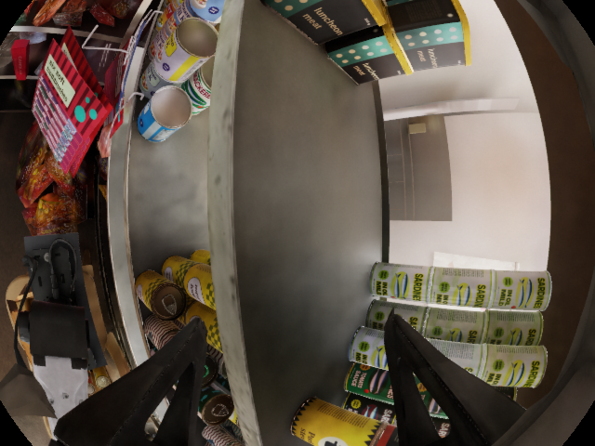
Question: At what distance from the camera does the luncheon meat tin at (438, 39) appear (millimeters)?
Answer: 165 mm

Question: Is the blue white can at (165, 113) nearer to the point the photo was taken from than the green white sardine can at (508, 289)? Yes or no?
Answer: no

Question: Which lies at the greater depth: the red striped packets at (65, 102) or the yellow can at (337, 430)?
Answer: the red striped packets

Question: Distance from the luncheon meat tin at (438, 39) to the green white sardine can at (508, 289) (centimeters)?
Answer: 29.6 cm

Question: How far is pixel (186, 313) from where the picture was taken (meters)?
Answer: 0.303 m

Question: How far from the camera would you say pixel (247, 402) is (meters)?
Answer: 0.132 m

